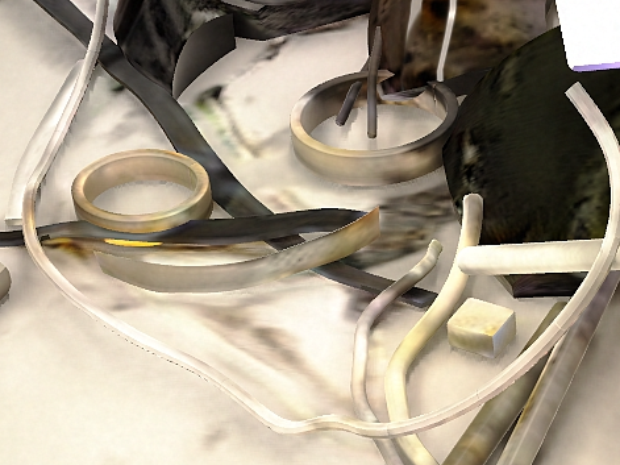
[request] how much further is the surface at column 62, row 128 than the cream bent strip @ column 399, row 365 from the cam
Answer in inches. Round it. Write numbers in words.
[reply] five inches
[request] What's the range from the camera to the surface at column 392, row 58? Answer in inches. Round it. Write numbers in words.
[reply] thirty-five inches
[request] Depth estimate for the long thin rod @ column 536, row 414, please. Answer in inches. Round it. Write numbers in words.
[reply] thirty inches
